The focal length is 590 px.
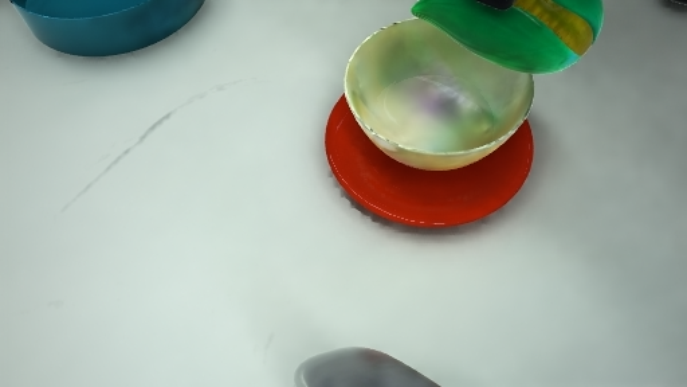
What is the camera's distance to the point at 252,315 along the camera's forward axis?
24.3 centimetres

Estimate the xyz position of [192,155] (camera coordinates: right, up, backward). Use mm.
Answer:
(-74, 19, -290)

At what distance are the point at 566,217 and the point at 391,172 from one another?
80mm

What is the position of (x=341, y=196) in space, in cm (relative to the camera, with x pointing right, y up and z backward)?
(-0.1, -0.2, -27.3)

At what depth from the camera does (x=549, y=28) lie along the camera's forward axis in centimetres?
19.5

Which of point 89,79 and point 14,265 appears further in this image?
point 89,79

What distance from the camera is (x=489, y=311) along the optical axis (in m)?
0.239

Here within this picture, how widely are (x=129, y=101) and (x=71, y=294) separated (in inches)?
4.29

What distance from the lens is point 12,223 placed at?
27.3cm

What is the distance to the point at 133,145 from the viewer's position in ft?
0.967

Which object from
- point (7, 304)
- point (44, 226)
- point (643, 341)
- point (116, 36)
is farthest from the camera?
point (116, 36)

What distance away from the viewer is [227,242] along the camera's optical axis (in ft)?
0.861

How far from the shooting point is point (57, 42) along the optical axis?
32.5 centimetres

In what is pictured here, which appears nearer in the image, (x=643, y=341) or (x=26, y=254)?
(x=643, y=341)

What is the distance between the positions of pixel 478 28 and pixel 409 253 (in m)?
0.099

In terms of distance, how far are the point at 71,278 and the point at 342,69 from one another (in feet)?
0.550

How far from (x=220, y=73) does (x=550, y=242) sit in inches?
7.44

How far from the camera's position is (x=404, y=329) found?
0.777 ft

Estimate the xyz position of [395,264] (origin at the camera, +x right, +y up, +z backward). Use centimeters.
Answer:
(2.2, -3.0, -25.3)

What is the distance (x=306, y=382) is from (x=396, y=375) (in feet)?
0.066

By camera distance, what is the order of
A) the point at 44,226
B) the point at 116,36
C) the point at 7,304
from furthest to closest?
the point at 116,36, the point at 44,226, the point at 7,304

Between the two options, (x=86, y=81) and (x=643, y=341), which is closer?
(x=643, y=341)

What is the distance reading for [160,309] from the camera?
0.246 meters
